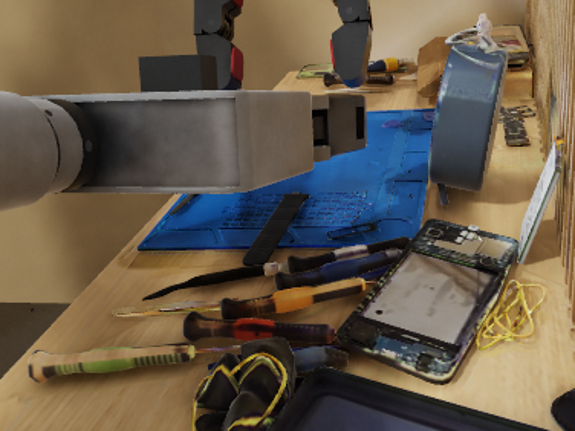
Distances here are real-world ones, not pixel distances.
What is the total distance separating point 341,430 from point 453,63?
303 mm

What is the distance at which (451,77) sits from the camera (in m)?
0.525

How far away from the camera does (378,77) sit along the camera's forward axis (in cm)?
91.1

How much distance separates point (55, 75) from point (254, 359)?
1017 mm

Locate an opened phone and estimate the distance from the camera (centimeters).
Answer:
(459, 281), 46.2 centimeters

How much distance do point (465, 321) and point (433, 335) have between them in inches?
0.97

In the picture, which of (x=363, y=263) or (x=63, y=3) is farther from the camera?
(x=63, y=3)

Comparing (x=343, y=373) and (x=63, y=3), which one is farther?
(x=63, y=3)

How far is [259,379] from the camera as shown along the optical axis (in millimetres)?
386

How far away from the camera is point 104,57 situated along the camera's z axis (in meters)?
1.243

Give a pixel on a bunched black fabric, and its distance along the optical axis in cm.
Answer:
[268, 366], 39.1 cm

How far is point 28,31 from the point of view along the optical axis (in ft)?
4.129

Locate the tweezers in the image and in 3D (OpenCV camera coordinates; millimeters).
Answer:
(126, 312), at (-109, 66, 496)

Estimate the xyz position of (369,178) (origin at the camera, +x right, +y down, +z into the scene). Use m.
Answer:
(0.076, -0.034, 0.646)

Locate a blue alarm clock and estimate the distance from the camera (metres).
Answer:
(485,69), 0.522 metres

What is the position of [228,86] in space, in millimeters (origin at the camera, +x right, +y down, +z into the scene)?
(-55, -124, 691)

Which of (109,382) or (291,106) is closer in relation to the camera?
(291,106)

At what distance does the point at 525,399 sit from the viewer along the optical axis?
36.1 cm

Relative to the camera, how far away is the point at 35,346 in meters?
0.481

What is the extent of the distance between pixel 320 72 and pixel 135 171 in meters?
0.711

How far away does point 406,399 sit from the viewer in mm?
362
